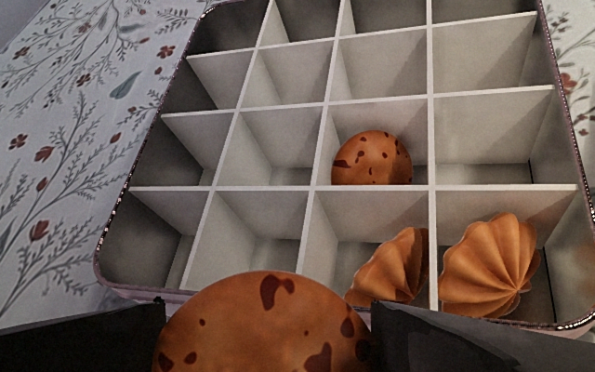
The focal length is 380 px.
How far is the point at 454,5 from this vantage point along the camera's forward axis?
0.219m

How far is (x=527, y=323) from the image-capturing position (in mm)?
106

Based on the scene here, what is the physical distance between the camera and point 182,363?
0.063 metres

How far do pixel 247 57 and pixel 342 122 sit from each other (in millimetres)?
73

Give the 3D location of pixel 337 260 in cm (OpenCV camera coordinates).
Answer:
(2.0, 3.6, 18.6)

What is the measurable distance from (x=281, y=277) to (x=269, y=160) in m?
0.157

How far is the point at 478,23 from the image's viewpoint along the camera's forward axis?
176 mm

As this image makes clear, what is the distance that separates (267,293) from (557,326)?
3.42 inches

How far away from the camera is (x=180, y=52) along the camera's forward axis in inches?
12.68

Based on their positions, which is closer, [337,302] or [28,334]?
[28,334]

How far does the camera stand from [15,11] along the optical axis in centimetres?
45.6

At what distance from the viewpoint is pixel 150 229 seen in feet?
0.642

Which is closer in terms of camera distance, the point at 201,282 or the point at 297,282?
the point at 297,282

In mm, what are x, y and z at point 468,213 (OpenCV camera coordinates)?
(65, 11, 147)

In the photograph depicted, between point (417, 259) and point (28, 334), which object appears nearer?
point (28, 334)

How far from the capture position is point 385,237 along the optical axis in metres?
0.179

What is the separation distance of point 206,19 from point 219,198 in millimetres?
136
